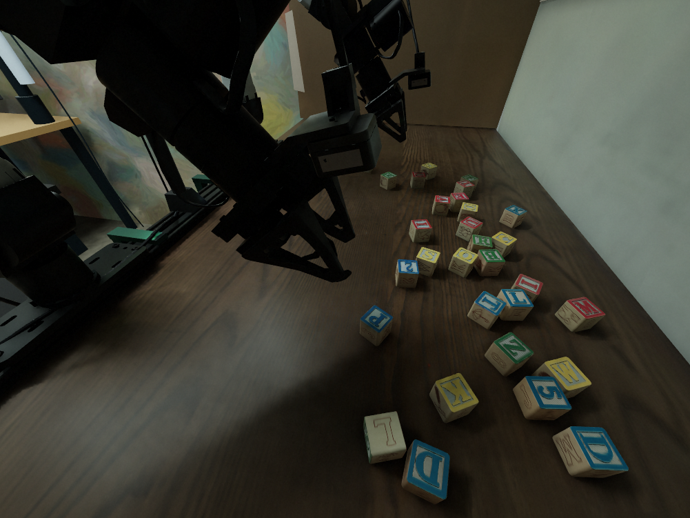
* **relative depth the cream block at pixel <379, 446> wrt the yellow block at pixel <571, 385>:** -3.5 cm
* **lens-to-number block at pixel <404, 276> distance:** 37.1 cm
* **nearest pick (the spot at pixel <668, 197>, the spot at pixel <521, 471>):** The spot at pixel <521, 471>
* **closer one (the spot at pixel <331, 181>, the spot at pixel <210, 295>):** The spot at pixel <331, 181>
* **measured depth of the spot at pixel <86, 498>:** 21.4 cm
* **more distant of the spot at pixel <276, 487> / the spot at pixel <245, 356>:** The spot at pixel <245, 356>
